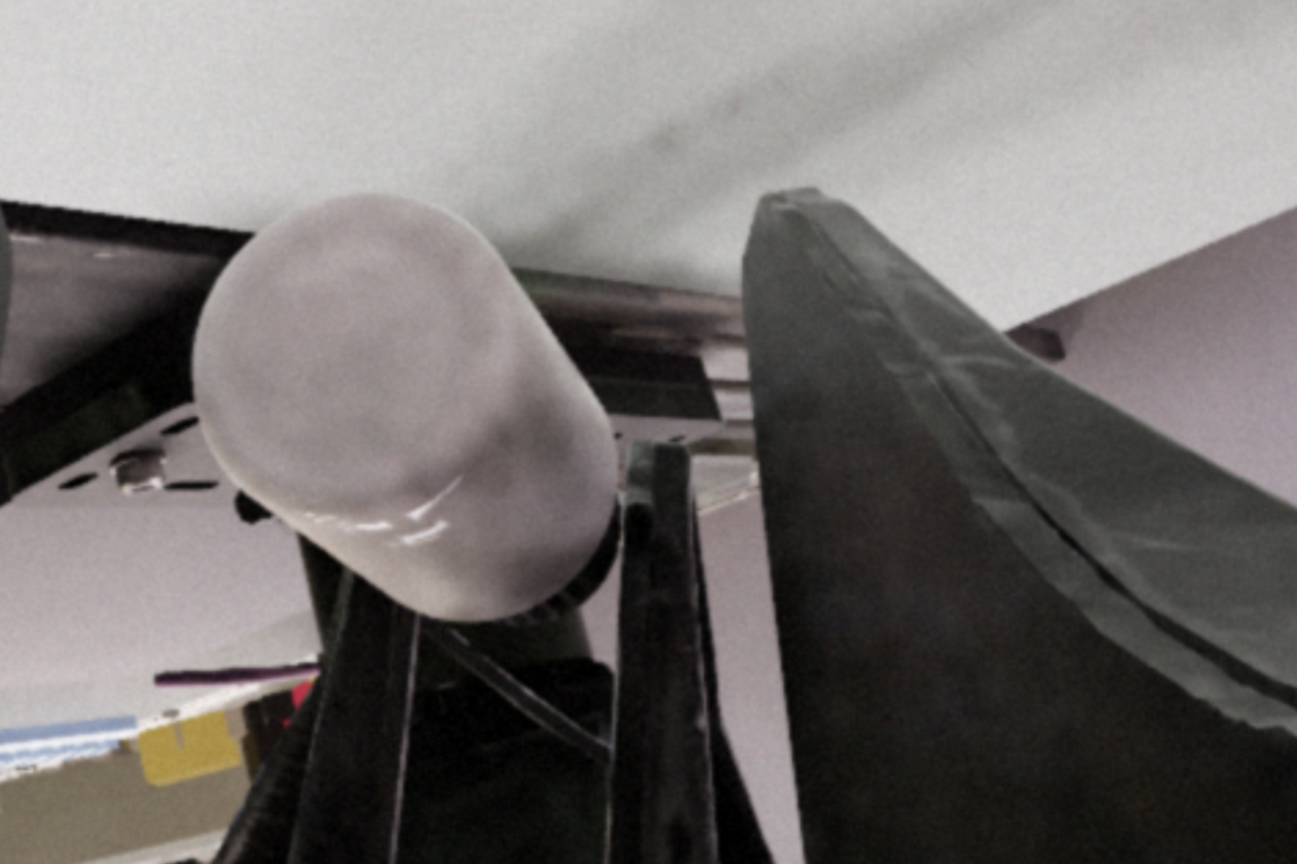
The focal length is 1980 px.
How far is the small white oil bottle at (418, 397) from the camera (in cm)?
11.3
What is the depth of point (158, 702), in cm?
89.6
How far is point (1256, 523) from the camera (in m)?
0.083
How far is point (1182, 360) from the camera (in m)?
0.670
